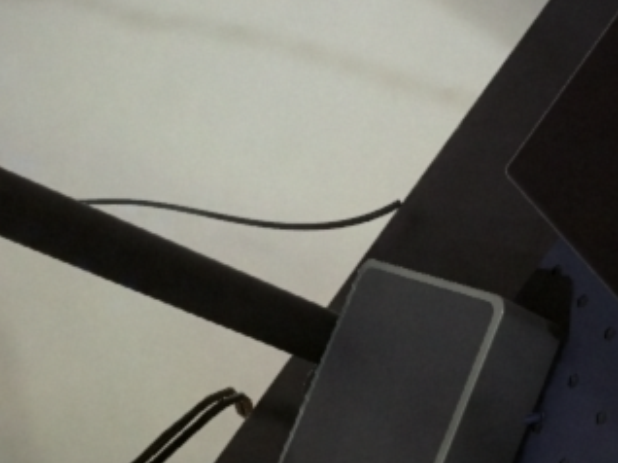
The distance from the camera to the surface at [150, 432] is five feet.
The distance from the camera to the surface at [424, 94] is five feet.
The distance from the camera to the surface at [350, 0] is five feet.
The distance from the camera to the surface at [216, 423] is six feet.
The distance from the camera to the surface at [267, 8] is five feet.
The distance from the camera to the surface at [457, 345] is two feet.
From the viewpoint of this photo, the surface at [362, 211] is five feet away.
